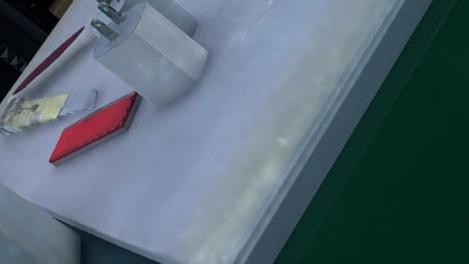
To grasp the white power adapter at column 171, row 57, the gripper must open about 6 centimeters.
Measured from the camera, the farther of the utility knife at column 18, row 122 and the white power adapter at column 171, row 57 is the utility knife.
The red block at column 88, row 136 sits 80 centimeters from the camera.
